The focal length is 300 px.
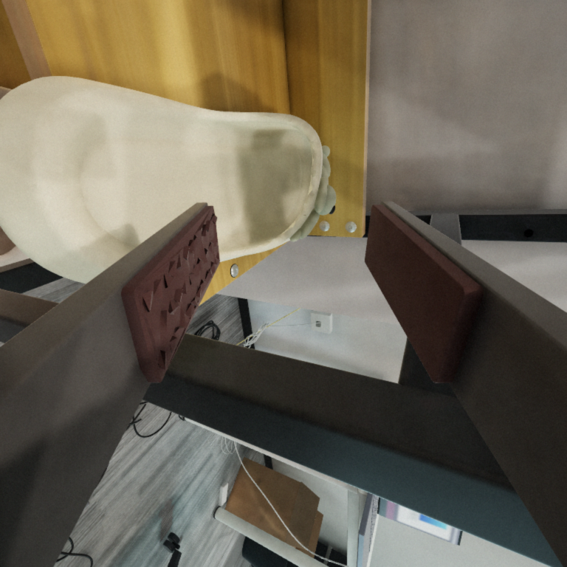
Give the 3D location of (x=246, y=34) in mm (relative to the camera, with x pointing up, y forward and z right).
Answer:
(193, 229, -29)

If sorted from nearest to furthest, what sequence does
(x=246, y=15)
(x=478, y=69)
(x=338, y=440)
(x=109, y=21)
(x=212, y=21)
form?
(x=338, y=440), (x=109, y=21), (x=212, y=21), (x=246, y=15), (x=478, y=69)

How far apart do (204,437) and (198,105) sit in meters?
1.465

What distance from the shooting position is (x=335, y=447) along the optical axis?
3.53 inches

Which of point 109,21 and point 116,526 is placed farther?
point 116,526

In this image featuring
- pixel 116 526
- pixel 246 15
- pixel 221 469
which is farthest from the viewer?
pixel 221 469

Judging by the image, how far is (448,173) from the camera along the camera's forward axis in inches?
12.33

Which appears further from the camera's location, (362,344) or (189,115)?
(362,344)

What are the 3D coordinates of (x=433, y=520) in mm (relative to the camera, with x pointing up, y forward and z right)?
(-763, 951, 480)

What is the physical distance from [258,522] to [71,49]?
191.6cm

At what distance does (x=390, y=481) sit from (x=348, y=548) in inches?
53.69

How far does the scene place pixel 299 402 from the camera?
96 millimetres

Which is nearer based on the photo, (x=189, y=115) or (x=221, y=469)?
(x=189, y=115)

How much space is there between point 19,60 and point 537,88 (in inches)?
23.80

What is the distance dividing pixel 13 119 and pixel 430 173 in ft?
1.115

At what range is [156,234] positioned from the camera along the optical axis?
0.065 m

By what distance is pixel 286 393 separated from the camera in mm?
100

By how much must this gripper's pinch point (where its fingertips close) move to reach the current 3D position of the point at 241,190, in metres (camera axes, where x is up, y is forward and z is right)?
(0.049, 0.111, -0.032)

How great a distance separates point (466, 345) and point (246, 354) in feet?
0.291

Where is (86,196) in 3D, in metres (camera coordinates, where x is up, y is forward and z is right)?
(0.033, 0.114, -0.076)

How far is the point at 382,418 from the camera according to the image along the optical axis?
87 mm

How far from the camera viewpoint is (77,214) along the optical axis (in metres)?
0.108

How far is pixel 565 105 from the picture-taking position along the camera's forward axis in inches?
10.07

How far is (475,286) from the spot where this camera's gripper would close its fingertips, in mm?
60

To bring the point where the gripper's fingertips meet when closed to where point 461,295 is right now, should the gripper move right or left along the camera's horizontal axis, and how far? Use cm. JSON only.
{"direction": "right", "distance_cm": 2.3}

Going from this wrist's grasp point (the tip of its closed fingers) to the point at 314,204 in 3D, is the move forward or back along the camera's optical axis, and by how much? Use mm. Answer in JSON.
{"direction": "forward", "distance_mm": 101}

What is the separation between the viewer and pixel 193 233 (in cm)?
7.2
